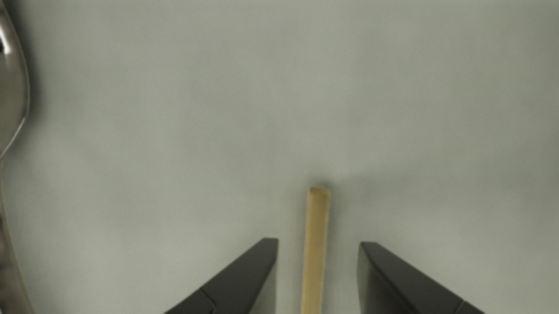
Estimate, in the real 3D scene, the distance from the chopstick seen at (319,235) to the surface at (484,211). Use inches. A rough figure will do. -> About 2 inches
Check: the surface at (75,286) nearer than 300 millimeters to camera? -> Yes
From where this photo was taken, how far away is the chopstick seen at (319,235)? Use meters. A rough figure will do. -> About 0.12 meters
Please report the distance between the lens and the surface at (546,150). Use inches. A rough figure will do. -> About 5 inches
